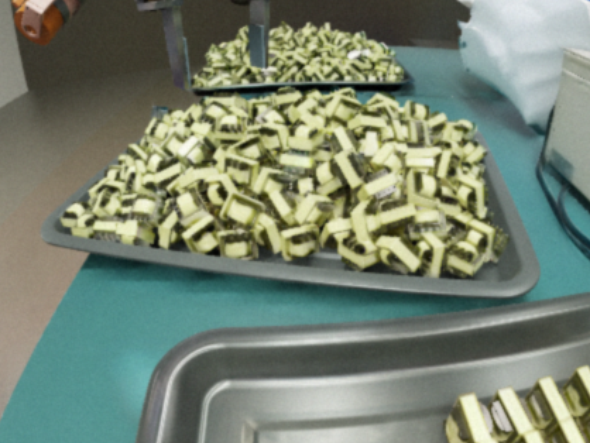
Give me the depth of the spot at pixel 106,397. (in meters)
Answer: Roughly 0.191 meters.
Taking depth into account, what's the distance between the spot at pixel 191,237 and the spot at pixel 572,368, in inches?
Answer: Roughly 10.0 inches.
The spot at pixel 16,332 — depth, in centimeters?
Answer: Roughly 112.6 centimeters.
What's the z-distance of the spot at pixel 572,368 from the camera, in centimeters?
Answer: Roughly 18.0 centimeters.
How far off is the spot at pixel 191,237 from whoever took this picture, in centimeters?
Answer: Roughly 26.3 centimeters.
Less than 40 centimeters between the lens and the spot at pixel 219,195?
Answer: Yes.
